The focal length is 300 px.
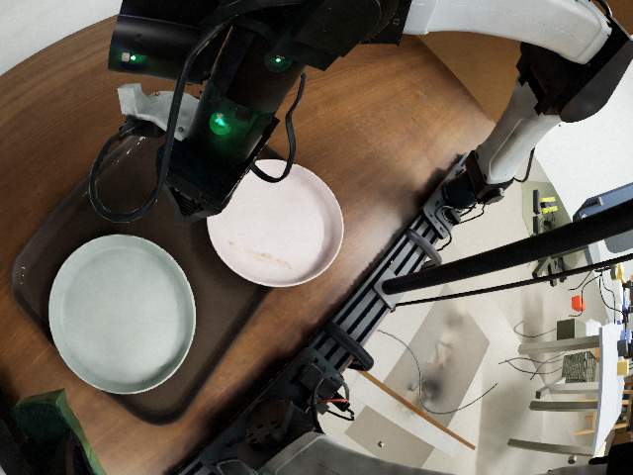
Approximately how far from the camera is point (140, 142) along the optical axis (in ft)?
1.197

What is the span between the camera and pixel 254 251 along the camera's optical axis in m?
0.380

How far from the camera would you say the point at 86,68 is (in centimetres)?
35.4

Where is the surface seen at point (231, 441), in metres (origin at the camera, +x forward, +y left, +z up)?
(0.277, 0.098, -0.236)

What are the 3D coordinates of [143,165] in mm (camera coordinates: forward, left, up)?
(360, 242, 101)

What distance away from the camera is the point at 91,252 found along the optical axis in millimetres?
290

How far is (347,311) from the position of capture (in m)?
0.409

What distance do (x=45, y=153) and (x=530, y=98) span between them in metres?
0.637

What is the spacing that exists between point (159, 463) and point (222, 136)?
38.2cm

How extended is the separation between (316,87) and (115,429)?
2.141 ft

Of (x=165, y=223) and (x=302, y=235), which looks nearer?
(x=165, y=223)

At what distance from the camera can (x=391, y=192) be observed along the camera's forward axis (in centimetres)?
52.7

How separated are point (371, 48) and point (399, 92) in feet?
0.520

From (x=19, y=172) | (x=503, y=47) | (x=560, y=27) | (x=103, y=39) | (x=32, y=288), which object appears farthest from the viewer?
(x=503, y=47)

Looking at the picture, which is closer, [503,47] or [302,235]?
[302,235]

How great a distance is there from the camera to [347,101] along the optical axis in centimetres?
55.8

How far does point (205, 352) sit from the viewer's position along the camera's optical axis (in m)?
0.328
